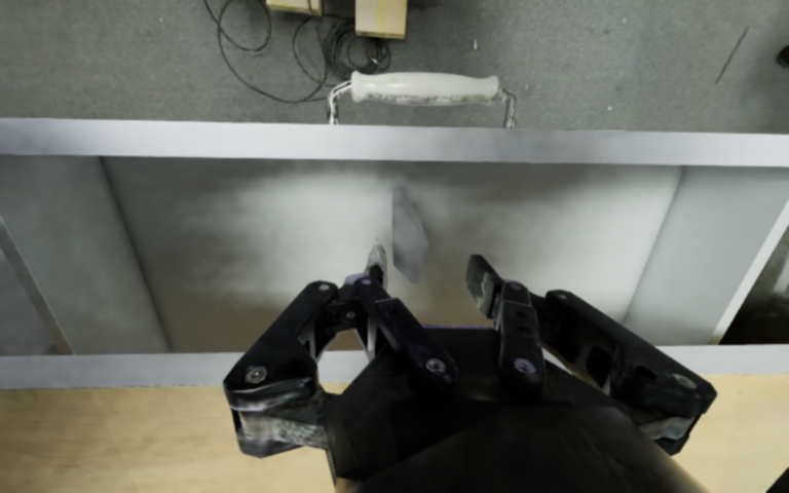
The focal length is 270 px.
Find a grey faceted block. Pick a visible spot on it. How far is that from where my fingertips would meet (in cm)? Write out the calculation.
Where the fingertips would meet: at (425, 266), depth ≈ 17.5 cm
Grey faceted block: at (413, 239), depth ≈ 19.1 cm
Ahead = object depth − fingertip depth = 19.1 − 17.5 = 1.6 cm
Right of the fingertips ≈ -0.7 cm
Down from the fingertips ≈ -1.8 cm
Total distance = √(ahead² + right² + down²) = √(1.6² + (-0.7)² + (-1.8)²) = 2.5 cm
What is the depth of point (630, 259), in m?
0.299
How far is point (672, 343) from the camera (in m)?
0.274
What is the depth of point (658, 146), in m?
0.153
